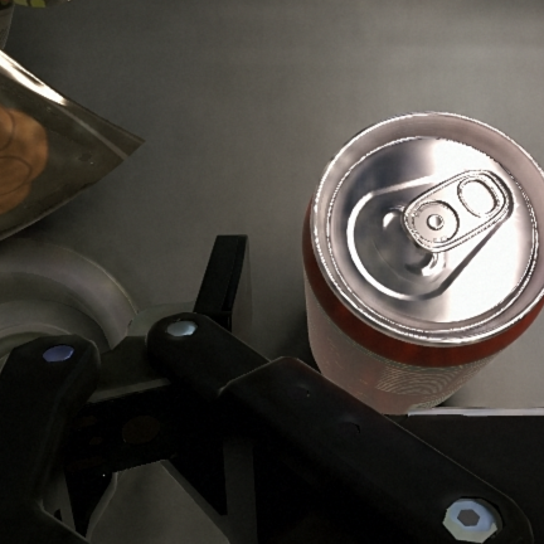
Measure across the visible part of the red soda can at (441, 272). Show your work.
Physical size ≈ 5.4 cm
Endpoints: (314, 189), (526, 328)
Size in the image = sqrt((526 - 314)^2 + (328 - 189)^2) = 254 px
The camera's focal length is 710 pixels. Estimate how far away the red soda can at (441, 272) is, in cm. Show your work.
Depth = focal length * physical size / size in the image = 710 * 5.4 / 254 = 15.1 cm
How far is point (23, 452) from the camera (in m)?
0.088
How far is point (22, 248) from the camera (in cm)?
26.3
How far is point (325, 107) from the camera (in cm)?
28.0
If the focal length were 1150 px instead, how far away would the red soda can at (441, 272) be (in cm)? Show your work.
Depth = focal length * physical size / size in the image = 1150 * 5.4 / 254 = 24.4 cm
